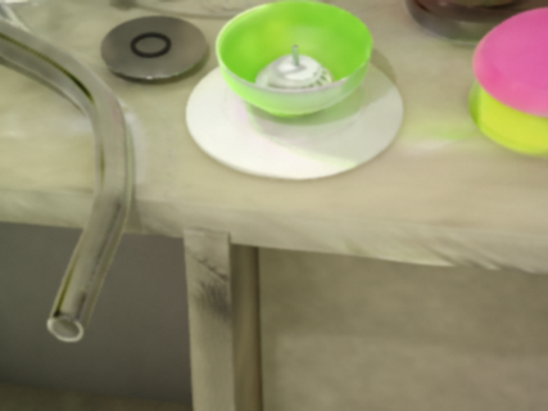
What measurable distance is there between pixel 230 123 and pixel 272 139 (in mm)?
52

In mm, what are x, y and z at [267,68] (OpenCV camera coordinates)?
(-7, -141, 2188)

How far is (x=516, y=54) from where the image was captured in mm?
2158

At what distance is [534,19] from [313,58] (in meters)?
0.23

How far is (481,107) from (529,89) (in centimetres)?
7.1

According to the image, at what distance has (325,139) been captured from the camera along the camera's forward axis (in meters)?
2.14

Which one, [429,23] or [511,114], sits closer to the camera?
[511,114]

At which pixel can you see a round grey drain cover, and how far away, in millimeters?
(180, 34), 2290 millimeters

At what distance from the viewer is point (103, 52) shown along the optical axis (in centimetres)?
226.8

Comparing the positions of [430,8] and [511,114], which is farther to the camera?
[430,8]

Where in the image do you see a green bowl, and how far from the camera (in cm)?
(289, 27), 223.0 cm

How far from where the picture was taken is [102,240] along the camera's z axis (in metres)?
2.01

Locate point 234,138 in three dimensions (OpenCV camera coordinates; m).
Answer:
(-0.040, -0.068, 2.151)

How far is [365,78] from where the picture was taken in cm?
221.7

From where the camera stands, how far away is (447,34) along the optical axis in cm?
229.1

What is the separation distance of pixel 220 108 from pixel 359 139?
150 millimetres

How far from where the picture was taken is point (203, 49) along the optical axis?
2.27 m

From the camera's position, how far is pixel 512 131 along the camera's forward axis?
7.028 feet
